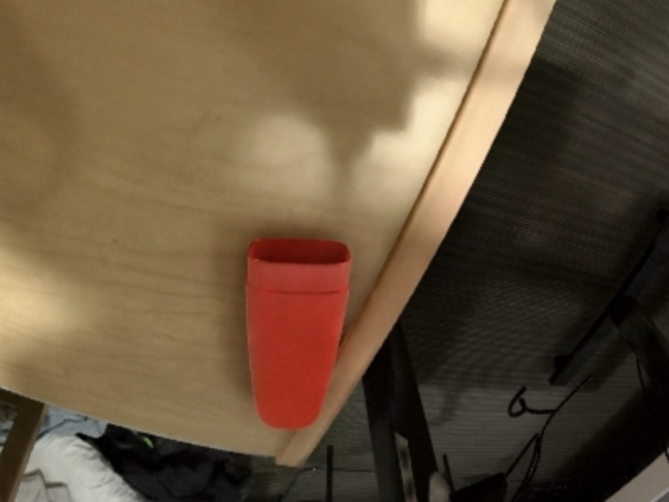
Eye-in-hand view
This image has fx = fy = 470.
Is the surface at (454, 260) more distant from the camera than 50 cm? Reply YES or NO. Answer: YES
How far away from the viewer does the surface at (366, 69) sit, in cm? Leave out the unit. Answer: 15.5
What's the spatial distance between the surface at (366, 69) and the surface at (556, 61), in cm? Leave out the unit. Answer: 86.5
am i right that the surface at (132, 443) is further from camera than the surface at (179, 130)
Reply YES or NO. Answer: YES
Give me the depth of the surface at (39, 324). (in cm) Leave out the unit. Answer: 21.4
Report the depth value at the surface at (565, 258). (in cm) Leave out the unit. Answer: 113.0
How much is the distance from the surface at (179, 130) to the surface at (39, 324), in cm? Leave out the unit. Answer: 14.1
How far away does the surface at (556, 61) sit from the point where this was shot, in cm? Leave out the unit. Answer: 82.7
